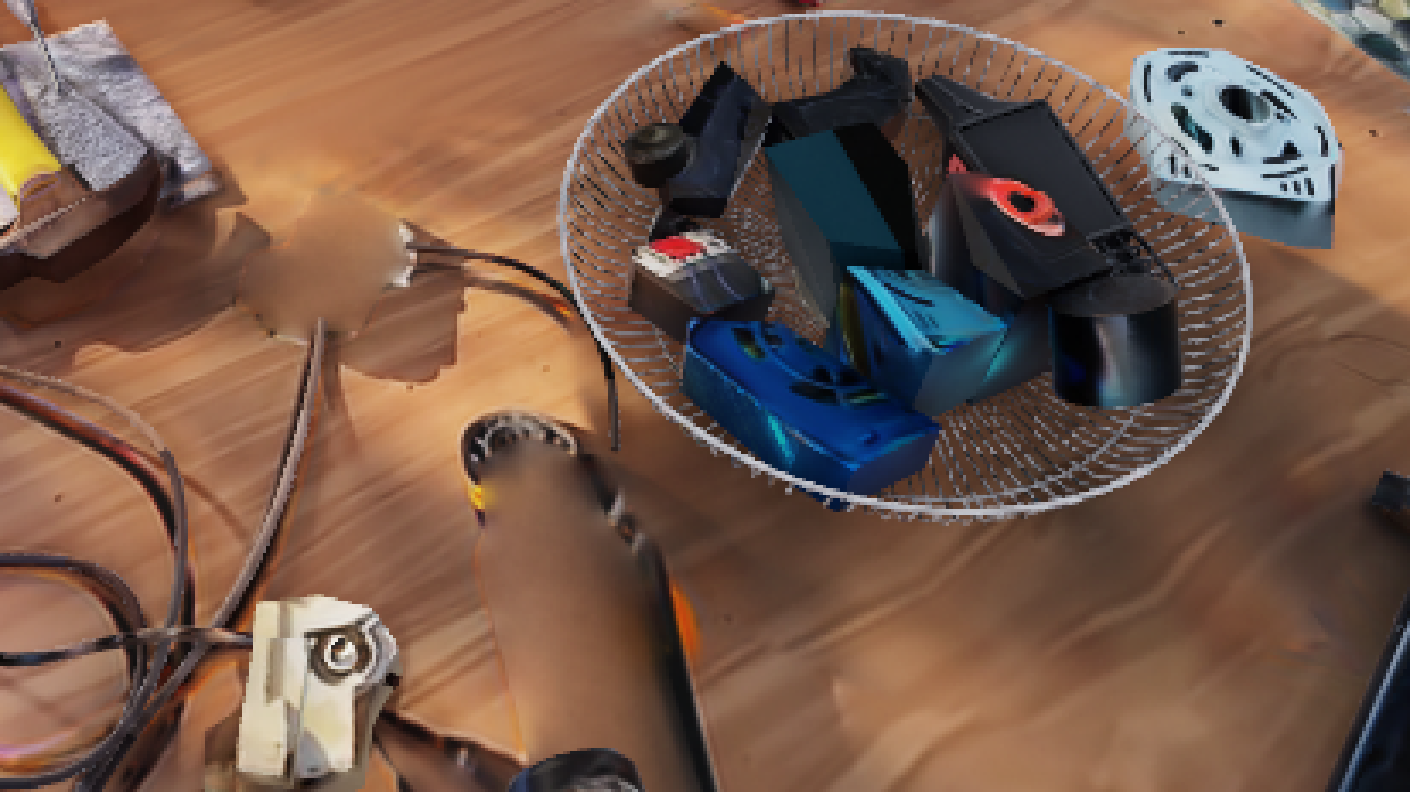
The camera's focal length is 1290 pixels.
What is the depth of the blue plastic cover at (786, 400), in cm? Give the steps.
Physical span ~ 12.3 cm
Endpoints: (686, 336), (905, 477)
Span in pixels = sqrt((905 - 686)**2 + (477 - 336)**2) = 260 px
Depth = focal length * physical span / span in pixels = 1290 * 12.3 / 260 = 61.0 cm
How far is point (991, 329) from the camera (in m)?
0.59
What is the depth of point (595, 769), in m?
0.47
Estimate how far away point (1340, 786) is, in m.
0.53
